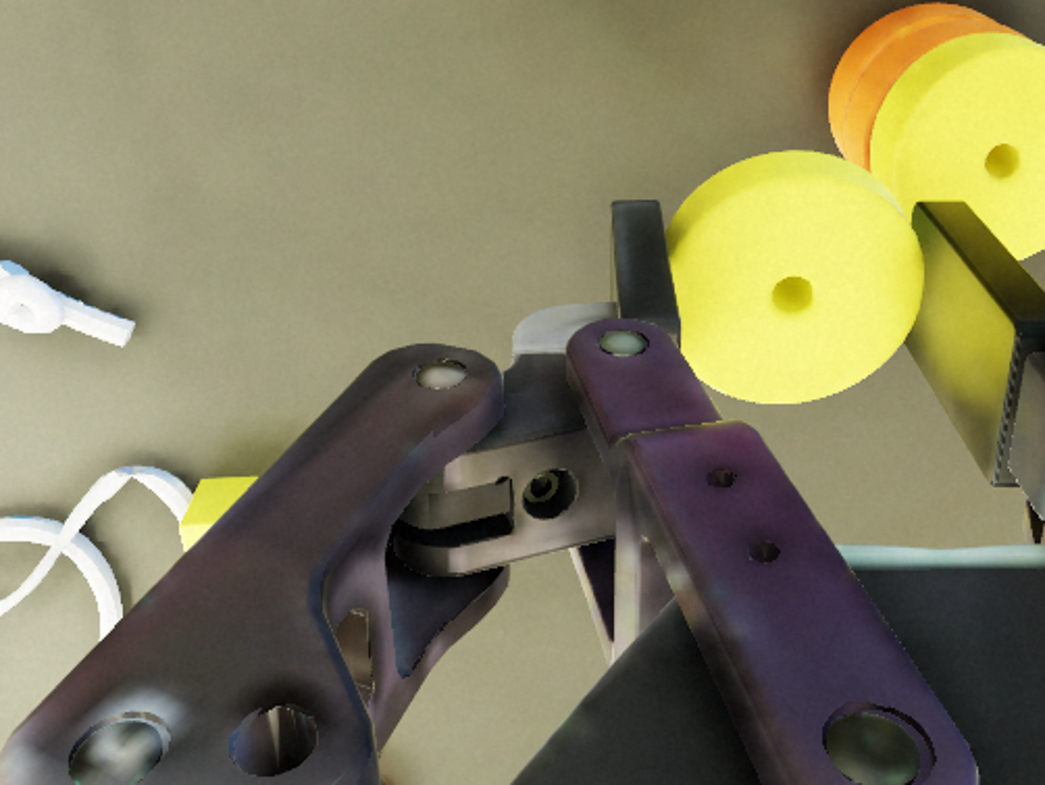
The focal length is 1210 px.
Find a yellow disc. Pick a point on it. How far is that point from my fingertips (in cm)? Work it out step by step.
Where the fingertips would meet: at (781, 259), depth ~ 17.1 cm
Yellow disc: at (804, 290), depth ~ 16.7 cm
Ahead = object depth - fingertip depth = 16.7 - 17.1 = -0.4 cm
Right of the fingertips ~ 0.2 cm
Down from the fingertips ~ 0.4 cm
Straight-line distance = sqrt(ahead**2 + right**2 + down**2) = sqrt((-0.4)**2 + 0.2**2 + 0.4**2) = 0.6 cm
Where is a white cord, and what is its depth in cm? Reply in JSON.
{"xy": [26, 292], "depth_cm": 21.5}
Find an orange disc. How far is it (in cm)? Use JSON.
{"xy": [912, 15], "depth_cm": 19.9}
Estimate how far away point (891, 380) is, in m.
0.235
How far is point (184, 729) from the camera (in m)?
0.079
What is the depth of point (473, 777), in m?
0.274
